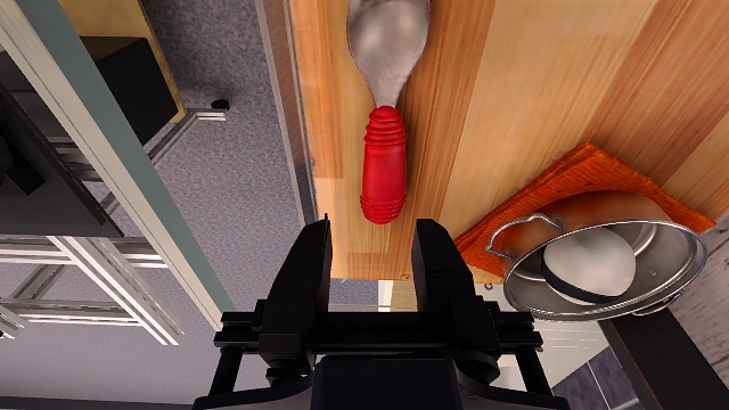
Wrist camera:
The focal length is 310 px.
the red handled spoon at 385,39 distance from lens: 126 mm
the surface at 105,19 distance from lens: 587 mm
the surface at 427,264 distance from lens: 105 mm
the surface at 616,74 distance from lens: 134 mm
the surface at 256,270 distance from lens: 1307 mm
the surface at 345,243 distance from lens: 220 mm
